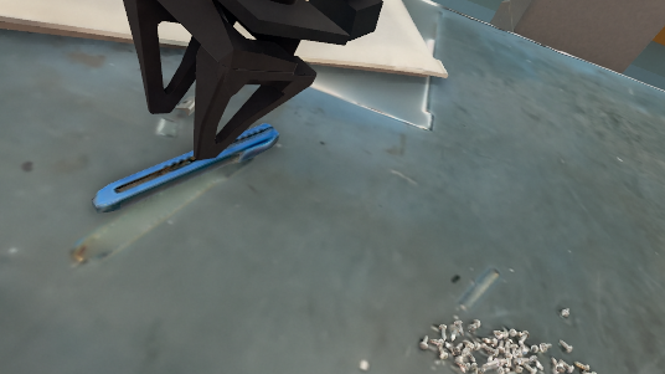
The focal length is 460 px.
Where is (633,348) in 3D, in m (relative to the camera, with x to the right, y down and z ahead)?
(0.195, 0.105, 0.302)

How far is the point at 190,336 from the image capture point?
0.758ft

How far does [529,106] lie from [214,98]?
361 millimetres

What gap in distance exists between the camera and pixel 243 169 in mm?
309

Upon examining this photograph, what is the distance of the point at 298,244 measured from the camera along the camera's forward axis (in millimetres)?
283

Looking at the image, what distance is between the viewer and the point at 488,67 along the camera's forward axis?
0.495 metres

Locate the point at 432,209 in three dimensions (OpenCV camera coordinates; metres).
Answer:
(0.072, 0.016, 0.333)

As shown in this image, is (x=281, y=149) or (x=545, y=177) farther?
(x=545, y=177)

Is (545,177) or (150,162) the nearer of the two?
(150,162)

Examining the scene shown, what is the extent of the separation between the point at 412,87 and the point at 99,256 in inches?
11.83

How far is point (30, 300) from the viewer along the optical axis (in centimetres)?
22.1

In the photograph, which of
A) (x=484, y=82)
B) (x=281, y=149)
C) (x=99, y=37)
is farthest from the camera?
(x=484, y=82)

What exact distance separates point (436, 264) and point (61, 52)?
1.002 feet

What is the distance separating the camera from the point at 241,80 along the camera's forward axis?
20.9cm

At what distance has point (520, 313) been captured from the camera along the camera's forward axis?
11.61 inches

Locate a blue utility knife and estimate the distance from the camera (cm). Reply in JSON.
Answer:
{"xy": [127, 188], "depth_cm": 26.6}

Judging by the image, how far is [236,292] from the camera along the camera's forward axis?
0.827 feet

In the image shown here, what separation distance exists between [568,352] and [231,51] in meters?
0.260
